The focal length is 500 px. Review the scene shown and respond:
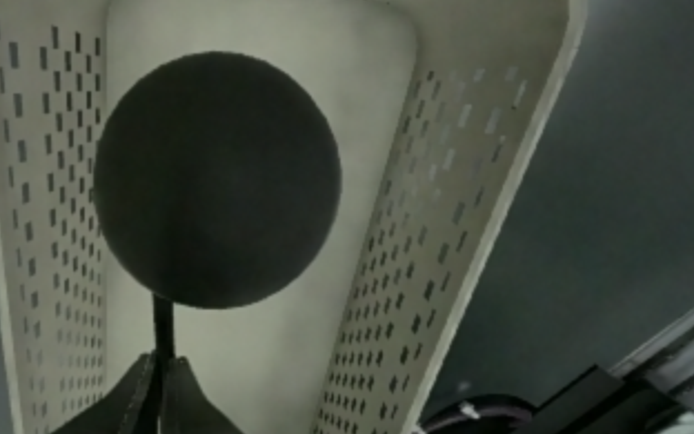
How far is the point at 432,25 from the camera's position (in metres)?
0.250

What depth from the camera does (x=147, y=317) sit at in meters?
0.285

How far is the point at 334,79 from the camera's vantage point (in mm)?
266

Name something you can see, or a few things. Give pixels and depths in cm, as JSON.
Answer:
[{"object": "dark ladle", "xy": [212, 210], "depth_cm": 10.3}]

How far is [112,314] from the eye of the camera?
0.280 metres

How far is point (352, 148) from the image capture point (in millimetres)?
277

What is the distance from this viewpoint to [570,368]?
0.344 m

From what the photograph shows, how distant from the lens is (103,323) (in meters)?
0.277

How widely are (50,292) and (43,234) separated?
29mm

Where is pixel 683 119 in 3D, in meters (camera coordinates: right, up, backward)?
(0.140, 0.033, -0.304)

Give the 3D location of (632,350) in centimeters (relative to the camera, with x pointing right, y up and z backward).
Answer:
(15.4, -8.9, -34.5)

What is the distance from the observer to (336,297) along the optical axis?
0.988 ft
